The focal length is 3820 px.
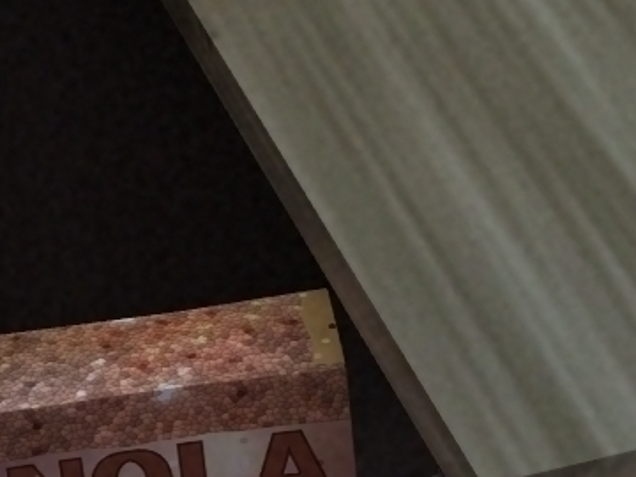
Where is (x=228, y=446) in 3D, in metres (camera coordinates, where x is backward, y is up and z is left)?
(-0.979, -0.053, 0.023)

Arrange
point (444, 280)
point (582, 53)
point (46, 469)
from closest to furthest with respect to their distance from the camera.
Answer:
point (444, 280), point (582, 53), point (46, 469)

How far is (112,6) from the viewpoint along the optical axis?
1.119 meters

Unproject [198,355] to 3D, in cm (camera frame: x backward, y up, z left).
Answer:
(-97.5, -3.0, 3.0)

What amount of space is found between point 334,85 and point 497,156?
0.049 meters

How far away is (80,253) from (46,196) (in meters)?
0.025

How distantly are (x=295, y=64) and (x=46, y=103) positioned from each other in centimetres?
23.5

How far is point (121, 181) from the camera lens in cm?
115.2

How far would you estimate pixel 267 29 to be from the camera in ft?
3.016

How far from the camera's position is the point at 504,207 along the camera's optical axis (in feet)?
2.794

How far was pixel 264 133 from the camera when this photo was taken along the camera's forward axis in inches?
34.83

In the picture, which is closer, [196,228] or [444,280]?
[444,280]

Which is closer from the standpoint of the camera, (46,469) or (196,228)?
(46,469)

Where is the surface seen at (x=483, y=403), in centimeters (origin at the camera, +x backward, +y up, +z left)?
(-79.1, -3.4, -3.4)

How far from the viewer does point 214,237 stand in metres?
1.176

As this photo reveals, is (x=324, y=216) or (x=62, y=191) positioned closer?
(x=324, y=216)

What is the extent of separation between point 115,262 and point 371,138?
0.301 meters

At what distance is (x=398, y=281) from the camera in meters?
0.829

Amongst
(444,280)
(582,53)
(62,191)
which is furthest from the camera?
(62,191)

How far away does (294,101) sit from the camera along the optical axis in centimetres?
89.2

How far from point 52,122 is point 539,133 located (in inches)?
11.33

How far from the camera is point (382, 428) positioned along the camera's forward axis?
1.144 m

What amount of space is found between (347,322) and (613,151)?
1.079 ft
